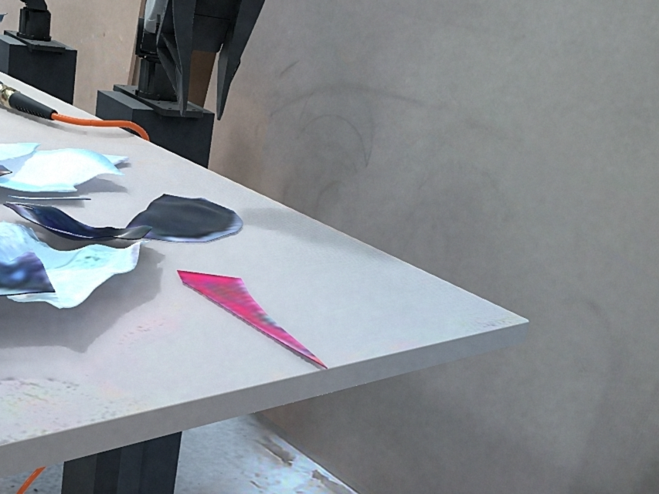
range the red triangular scrap near 229,299 to the dark scrap near 187,215 ... 205 mm.
the dark scrap near 187,215 distance from lens ... 810 mm.
closest between the orange hose near 142,133 and the red triangular scrap near 229,299 ... The red triangular scrap.
